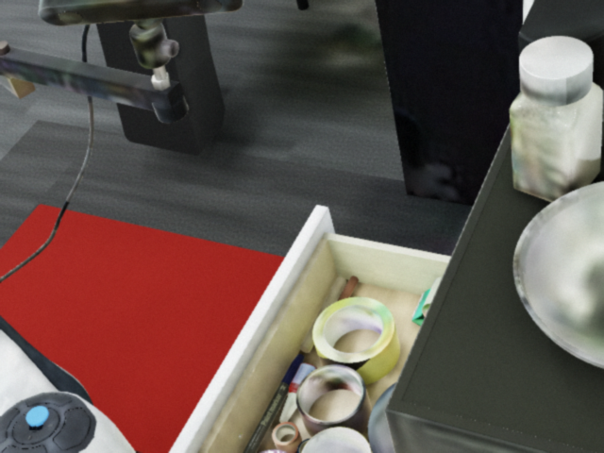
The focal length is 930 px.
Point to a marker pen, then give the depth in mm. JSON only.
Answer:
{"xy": [269, 415], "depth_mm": 1174}

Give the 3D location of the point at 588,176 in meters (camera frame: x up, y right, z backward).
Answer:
(0.031, 0.176, -0.567)

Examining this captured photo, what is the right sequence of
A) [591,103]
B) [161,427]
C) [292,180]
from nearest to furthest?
[591,103] → [161,427] → [292,180]

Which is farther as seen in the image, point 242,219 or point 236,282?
point 242,219

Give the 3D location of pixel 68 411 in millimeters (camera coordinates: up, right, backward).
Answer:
(-123, -155, -615)

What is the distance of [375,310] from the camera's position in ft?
3.97

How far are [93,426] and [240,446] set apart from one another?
555mm

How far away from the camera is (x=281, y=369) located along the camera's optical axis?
3.983 ft

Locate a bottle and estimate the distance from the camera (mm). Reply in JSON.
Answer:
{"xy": [558, 133], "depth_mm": 528}

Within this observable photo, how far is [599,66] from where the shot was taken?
596 millimetres

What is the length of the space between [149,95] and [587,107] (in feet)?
1.42

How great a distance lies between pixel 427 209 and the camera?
2413 mm

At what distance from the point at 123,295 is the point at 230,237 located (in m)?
0.32

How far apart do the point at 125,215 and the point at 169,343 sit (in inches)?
20.76

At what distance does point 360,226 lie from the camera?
95.18 inches

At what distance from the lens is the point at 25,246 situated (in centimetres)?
261.1

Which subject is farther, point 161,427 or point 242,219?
point 242,219

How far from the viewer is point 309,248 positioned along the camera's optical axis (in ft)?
4.11

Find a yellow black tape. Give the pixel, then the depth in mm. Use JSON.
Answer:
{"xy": [373, 317], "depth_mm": 1226}

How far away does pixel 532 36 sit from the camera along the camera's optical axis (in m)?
0.59

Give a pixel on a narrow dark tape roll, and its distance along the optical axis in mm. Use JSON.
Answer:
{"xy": [336, 379], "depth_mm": 1180}
